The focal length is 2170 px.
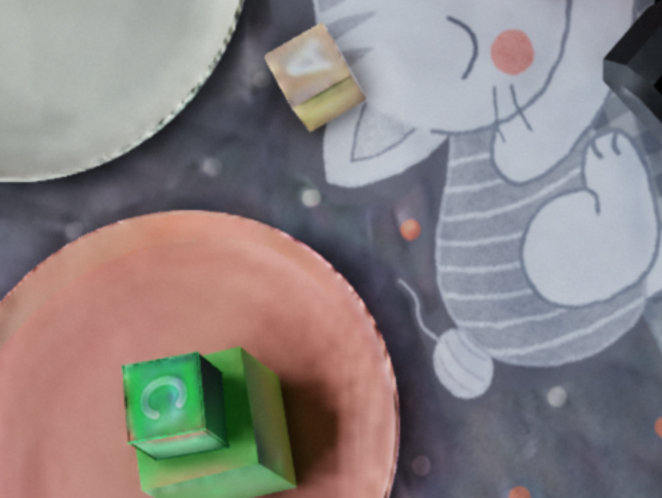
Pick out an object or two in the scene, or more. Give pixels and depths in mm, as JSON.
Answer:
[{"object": "small green cube", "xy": [167, 418], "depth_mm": 834}, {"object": "white plate", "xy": [48, 54], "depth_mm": 991}, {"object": "pink plate", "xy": [42, 421], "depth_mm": 936}, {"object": "small wooden block", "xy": [325, 90], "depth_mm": 923}]

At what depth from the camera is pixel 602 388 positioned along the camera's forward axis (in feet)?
2.886

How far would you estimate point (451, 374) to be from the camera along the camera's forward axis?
89.6 centimetres

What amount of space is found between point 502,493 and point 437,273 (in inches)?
3.91

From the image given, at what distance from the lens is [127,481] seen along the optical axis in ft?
3.011

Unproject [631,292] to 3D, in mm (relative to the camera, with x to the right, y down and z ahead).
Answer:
(124, 18, 892)

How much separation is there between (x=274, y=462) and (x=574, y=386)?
4.97 inches

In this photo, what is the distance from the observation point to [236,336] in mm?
926

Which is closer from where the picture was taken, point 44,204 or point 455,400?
point 455,400

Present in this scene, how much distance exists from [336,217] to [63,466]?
157 mm

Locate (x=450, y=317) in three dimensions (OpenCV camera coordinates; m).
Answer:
(0.050, 0.029, 0.905)

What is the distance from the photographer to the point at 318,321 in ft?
3.001

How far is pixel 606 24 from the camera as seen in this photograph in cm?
92.9

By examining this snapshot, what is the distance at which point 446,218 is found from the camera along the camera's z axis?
921 mm

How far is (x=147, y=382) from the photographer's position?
2.760 feet

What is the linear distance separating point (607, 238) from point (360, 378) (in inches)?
4.65
